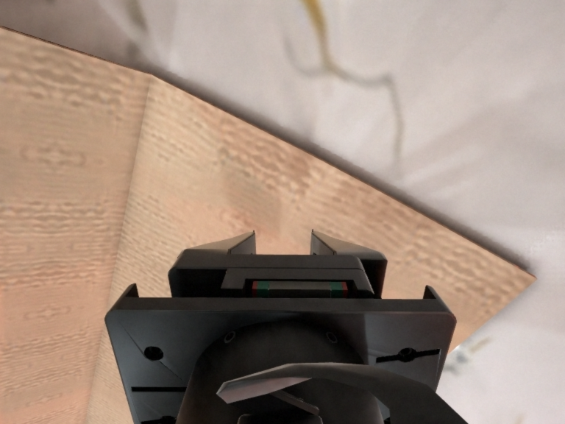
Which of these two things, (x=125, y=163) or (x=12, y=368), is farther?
(x=12, y=368)

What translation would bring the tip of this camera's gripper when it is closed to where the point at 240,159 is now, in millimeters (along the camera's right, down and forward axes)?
(-30, -55, 21)

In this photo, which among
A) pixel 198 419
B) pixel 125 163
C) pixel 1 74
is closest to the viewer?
pixel 198 419

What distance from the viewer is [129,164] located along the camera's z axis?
0.760ft

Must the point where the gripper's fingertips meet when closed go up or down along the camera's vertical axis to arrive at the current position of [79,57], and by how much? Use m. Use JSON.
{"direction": "up", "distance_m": 0.111}

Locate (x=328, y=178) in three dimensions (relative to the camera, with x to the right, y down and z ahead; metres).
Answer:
(0.031, -0.022, 0.195)

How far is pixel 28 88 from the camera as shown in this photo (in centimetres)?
17.3

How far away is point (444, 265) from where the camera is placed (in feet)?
0.65

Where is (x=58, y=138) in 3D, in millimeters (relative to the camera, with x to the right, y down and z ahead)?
(-151, -50, 197)

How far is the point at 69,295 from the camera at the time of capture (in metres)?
0.28

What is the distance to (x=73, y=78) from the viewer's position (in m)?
0.18

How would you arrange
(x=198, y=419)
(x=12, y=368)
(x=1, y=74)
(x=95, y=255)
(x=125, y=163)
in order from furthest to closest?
(x=12, y=368) > (x=95, y=255) > (x=125, y=163) > (x=1, y=74) > (x=198, y=419)

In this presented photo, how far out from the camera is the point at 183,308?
0.269 ft

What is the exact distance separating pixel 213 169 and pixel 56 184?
11.6 cm

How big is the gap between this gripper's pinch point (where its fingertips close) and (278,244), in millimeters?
41

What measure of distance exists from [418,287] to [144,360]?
0.603ft

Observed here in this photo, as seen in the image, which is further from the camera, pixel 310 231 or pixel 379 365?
pixel 310 231

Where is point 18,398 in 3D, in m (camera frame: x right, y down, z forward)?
(-0.307, 0.216, 0.339)

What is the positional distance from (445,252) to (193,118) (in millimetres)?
194

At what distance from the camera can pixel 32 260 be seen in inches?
9.54

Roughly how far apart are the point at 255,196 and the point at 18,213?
17.4cm

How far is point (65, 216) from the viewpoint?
23.2 cm

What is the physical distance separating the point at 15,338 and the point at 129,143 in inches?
9.16

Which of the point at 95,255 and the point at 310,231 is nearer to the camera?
the point at 310,231

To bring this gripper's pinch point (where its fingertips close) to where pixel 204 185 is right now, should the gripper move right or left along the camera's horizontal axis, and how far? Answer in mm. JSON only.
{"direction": "left", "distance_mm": 60}

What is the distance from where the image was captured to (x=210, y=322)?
0.08 m
